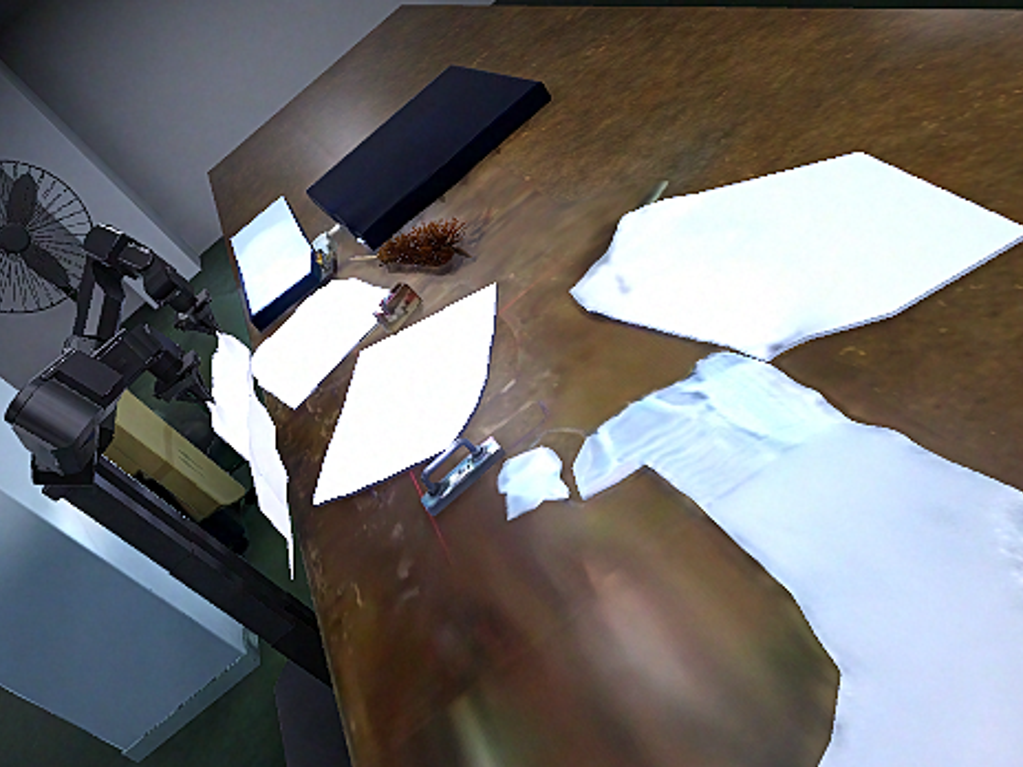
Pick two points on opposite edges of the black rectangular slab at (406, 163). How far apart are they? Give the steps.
Real span: about 81.7 cm
Endpoints: (339, 222), (510, 75)
Apparent span = sqrt((510 - 339)^2 + (222 - 75)^2) = 225 px
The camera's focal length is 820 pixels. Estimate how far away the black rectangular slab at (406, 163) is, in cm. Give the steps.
Distance from the camera = focal length * real span / apparent span = 820 * 81.7 / 225 = 297.8 cm
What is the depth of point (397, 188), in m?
2.84
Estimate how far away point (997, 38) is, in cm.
158.5
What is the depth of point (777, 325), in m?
1.40
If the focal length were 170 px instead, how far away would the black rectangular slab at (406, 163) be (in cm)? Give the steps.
Distance from the camera = focal length * real span / apparent span = 170 * 81.7 / 225 = 61.7 cm
